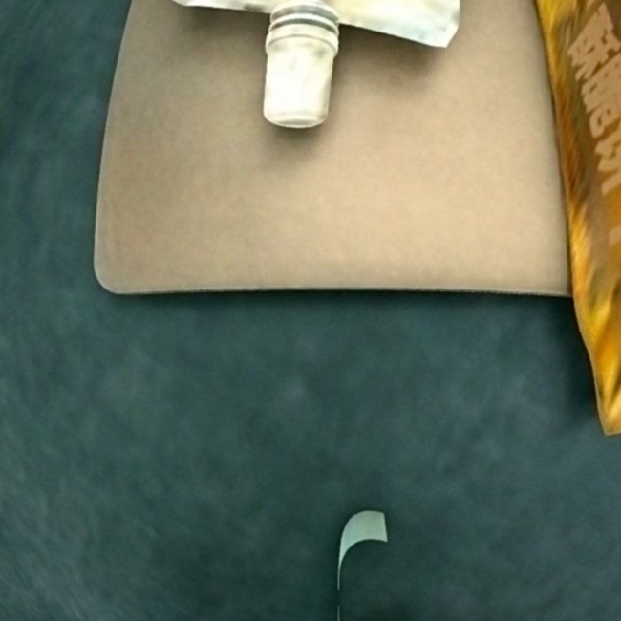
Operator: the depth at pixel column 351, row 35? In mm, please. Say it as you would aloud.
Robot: One hundred sixteen millimetres
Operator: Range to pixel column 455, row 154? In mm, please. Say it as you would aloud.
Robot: One hundred thirteen millimetres
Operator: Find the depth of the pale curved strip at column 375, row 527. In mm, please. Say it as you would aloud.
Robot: One hundred eighteen millimetres
